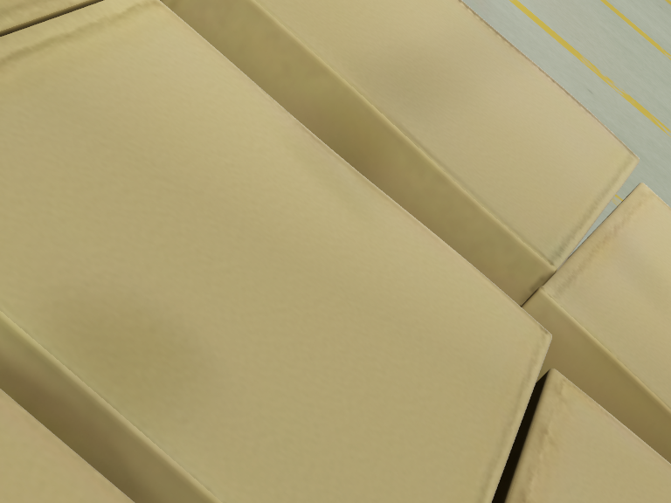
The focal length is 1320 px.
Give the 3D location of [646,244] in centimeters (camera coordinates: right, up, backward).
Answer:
(19.0, 0.4, -80.7)

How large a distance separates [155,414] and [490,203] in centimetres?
31.5

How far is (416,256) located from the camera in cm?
59.2

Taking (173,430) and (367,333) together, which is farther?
(367,333)

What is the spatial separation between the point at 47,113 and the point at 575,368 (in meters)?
0.313

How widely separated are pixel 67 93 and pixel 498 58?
416 millimetres

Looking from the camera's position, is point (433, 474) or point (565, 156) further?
point (565, 156)

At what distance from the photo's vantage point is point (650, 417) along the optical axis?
2.172ft

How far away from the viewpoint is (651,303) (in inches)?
29.25

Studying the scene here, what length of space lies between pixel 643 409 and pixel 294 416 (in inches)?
10.79

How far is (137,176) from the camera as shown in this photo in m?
0.496

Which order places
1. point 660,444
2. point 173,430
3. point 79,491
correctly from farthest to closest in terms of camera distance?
point 660,444 > point 173,430 > point 79,491

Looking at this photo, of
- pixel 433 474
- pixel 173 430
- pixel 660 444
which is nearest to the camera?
pixel 173 430

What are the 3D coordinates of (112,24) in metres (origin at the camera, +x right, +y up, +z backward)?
(-0.097, 0.099, -0.573)

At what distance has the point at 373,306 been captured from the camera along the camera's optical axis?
535mm

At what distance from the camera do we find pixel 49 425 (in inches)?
15.91

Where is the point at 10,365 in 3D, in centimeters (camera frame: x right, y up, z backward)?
(-9.9, -3.5, -40.1)

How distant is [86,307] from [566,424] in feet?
0.783

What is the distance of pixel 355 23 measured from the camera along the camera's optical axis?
748 mm

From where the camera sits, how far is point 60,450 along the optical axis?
36.7cm

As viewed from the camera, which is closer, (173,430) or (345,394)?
(173,430)

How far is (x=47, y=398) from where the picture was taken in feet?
1.315

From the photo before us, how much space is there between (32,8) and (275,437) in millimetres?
214
